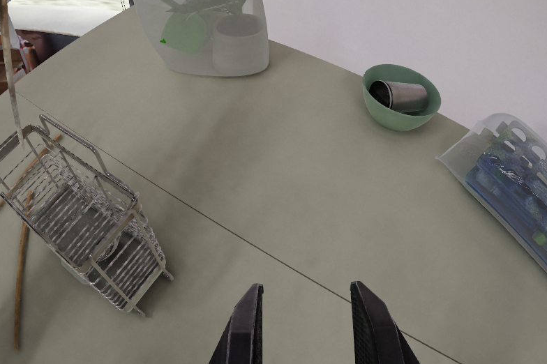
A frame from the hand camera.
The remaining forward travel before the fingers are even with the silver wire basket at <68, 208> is 26.4 cm.
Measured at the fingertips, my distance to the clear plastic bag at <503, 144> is 44.6 cm.
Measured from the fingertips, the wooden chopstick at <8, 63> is 34.1 cm away.
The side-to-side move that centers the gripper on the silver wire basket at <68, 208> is 29.2 cm left.
